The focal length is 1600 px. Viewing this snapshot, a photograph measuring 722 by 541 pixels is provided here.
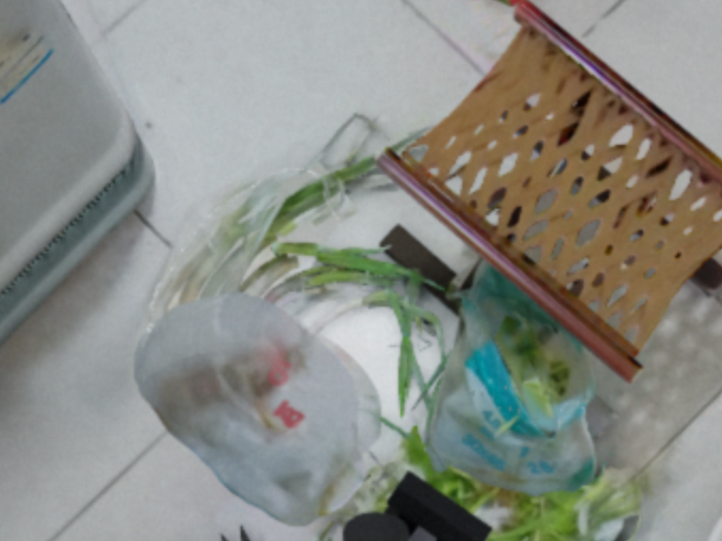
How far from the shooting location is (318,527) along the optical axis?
1.782m

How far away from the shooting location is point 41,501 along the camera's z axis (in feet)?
5.929

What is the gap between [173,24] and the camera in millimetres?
1928

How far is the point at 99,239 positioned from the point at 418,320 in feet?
1.224

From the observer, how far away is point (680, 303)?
1816 mm

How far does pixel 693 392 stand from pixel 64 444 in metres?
0.710

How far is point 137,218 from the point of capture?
1.876 metres

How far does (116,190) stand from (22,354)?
23.7 centimetres

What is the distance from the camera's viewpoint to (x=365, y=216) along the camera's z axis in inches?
73.25

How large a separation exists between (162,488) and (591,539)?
479mm

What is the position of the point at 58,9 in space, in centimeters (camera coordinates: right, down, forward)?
(-25.6, -22.1, 137.3)

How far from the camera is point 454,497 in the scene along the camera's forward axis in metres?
1.742

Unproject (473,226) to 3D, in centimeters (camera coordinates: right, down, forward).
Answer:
(10.6, -4.1, 151.1)

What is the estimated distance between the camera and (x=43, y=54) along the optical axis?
4.511 feet

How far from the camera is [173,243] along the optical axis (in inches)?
73.47

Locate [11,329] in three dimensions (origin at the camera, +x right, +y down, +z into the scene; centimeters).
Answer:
(-39.1, 6.6, 181.3)
